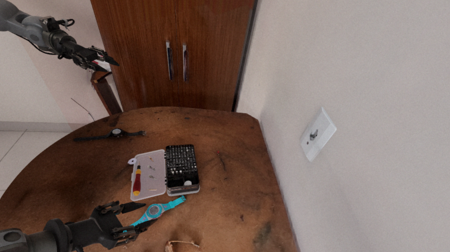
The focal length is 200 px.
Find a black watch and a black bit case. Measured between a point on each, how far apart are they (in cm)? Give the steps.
Black watch: pixel (117, 133), depth ≈ 67.6 cm
Black bit case: pixel (180, 160), depth ≈ 61.6 cm
Offset in the image plane ≈ 25.1 cm
Depth offset = 67.6 − 61.6 = 6.0 cm
Straight-line distance = √(offset in the image plane² + depth offset²) = √(25.1² + 6.0²) = 25.8 cm
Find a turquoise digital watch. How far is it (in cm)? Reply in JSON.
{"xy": [153, 209], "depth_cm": 52.3}
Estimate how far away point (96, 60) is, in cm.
133.6
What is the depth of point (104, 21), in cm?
95.6
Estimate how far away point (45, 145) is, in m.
1.704
